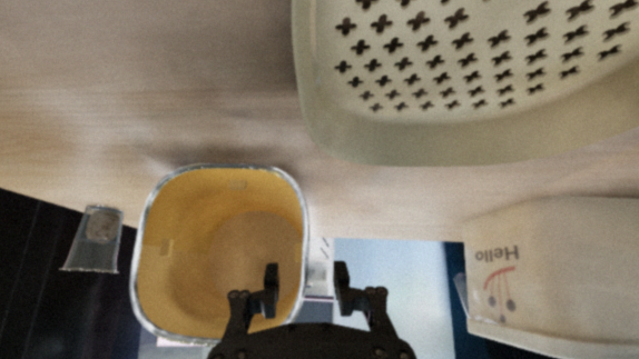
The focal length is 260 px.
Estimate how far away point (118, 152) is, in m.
0.213
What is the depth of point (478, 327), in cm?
31.9
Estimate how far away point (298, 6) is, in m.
0.070
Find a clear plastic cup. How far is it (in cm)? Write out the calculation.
Position in the image: (95, 251)
Edges: (88, 271), (94, 204)
Size in pixels = sqrt((94 - 88)**2 + (271 - 204)**2) = 67 px
Physical size ~ 9.6 cm
Depth = focal length * physical size / size in pixels = 260 * 9.6 / 67 = 37.3 cm
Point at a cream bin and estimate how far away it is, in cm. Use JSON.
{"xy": [609, 228], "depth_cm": 24.1}
